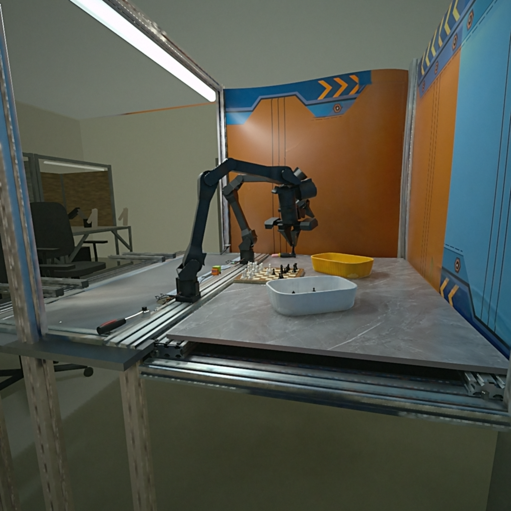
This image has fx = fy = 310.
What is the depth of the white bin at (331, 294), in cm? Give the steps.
Actual size ≈ 24.1 cm
Opposite edges: (269, 298), (356, 291)
Size in pixels = √((356 − 269)² + (298 − 291)²) = 87 px
Depth = focal length × actual size ÷ size in pixels = 310 × 24.1 ÷ 87 = 85.9 cm
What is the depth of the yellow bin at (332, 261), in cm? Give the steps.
Actual size ≈ 24.1 cm
Opposite edges: (311, 261), (371, 269)
Size in pixels = √((371 − 311)² + (269 − 261)²) = 61 px
Depth = focal length × actual size ÷ size in pixels = 310 × 24.1 ÷ 61 = 122.5 cm
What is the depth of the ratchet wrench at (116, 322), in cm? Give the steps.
Actual size ≈ 14.6 cm
Opposite edges: (96, 330), (150, 310)
Size in pixels = √((150 − 96)² + (330 − 310)²) = 58 px
Depth = focal length × actual size ÷ size in pixels = 310 × 14.6 ÷ 58 = 78.0 cm
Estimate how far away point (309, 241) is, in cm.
176.6
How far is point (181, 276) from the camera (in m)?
0.937
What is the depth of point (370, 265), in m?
1.217
